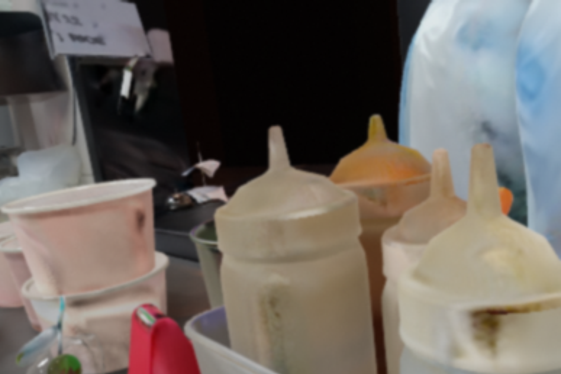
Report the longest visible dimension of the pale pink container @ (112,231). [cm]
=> approximately 11.4 centimeters
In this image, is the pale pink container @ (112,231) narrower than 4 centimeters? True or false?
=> false
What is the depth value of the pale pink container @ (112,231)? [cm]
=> approximately 42.6 centimeters
